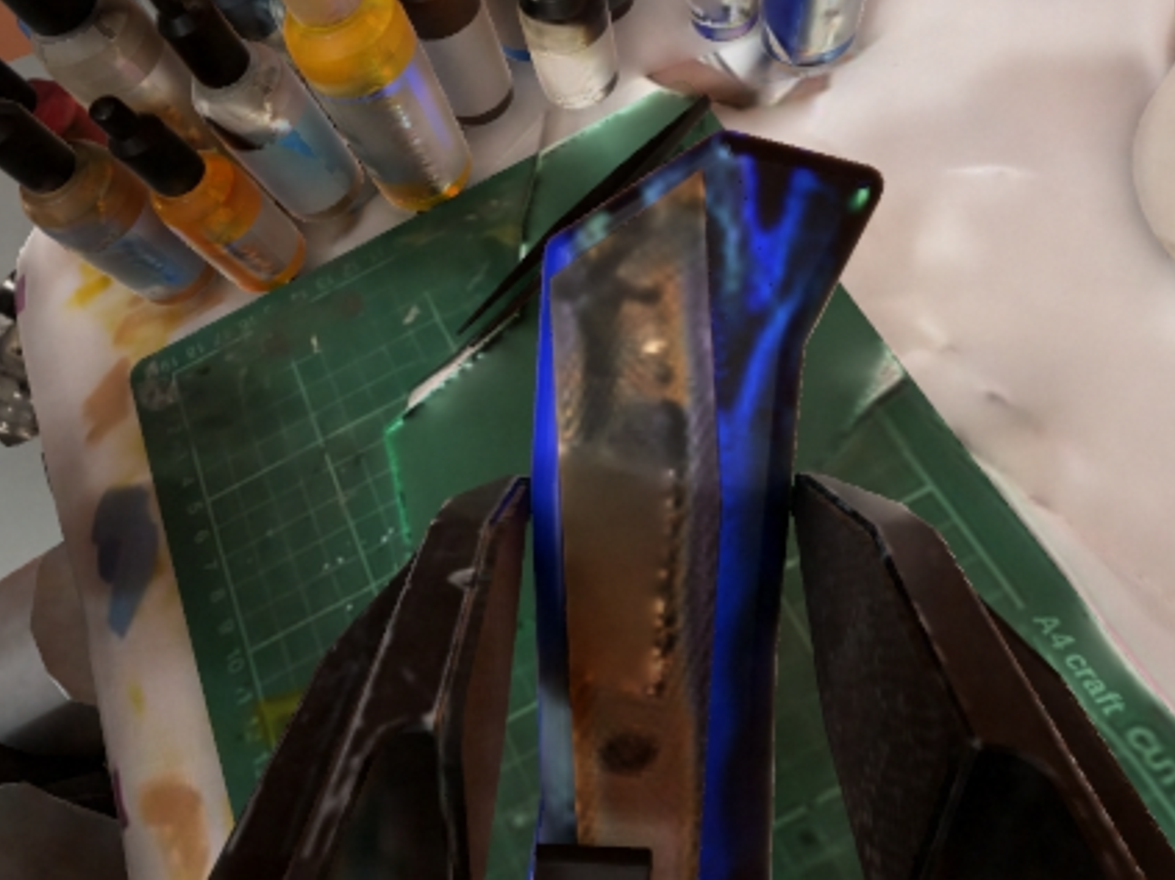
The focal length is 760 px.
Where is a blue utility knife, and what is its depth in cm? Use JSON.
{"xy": [718, 254], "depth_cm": 9.5}
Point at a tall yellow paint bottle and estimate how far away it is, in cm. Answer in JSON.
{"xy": [348, 81], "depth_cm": 21.1}
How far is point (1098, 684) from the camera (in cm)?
17.9
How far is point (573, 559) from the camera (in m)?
0.10
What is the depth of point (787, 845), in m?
0.18
